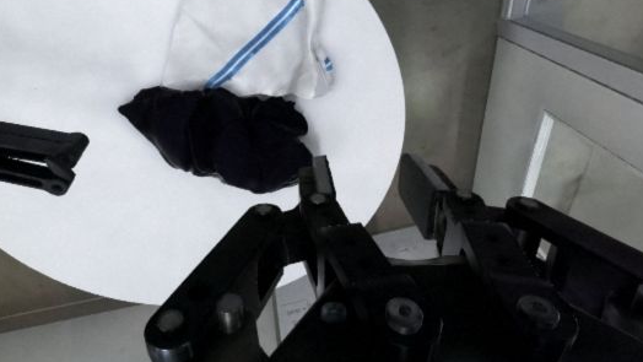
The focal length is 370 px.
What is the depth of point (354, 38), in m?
0.64
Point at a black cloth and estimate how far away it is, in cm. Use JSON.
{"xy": [182, 130], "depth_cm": 59.3}
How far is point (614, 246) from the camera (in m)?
0.10
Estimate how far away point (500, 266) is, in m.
0.09
